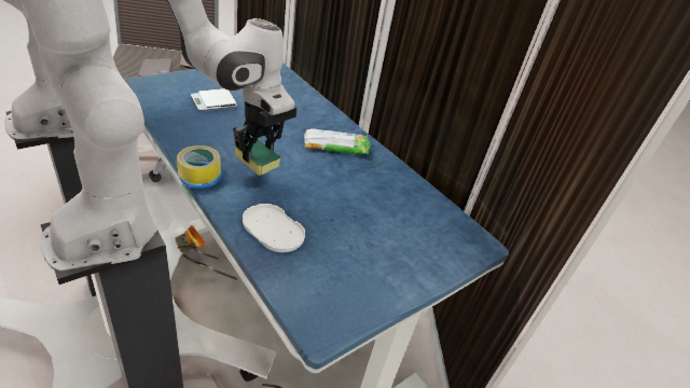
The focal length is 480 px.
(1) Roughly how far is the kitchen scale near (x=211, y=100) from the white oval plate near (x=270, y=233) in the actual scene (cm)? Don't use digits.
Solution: sixty-one centimetres
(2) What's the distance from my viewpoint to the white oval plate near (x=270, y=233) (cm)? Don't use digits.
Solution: one hundred twelve centimetres
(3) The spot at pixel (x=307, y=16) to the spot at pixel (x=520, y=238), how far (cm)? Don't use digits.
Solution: one hundred twelve centimetres
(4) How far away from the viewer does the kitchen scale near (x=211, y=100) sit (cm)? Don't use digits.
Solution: one hundred fifty-two centimetres
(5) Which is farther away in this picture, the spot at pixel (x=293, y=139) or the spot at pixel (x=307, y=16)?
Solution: the spot at pixel (x=307, y=16)
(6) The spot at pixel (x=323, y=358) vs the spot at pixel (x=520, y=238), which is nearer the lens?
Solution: the spot at pixel (x=323, y=358)
